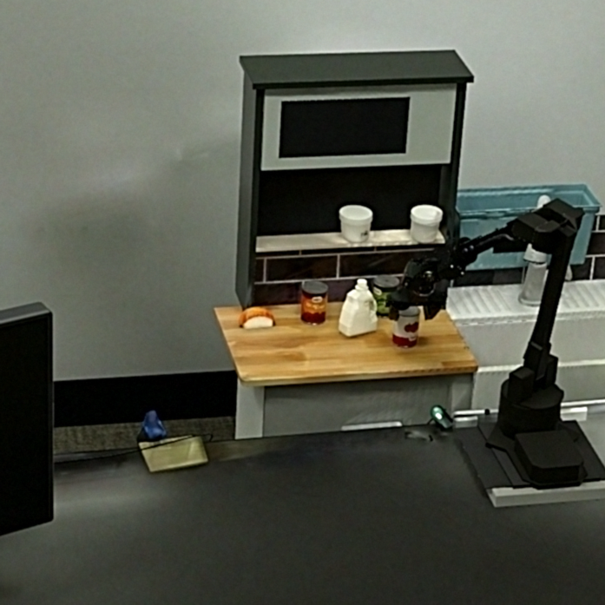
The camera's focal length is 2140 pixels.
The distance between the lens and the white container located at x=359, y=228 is 3.6 m.
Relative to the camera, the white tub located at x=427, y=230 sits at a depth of 3.6 m.
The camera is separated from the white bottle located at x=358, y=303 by 3.5 m.
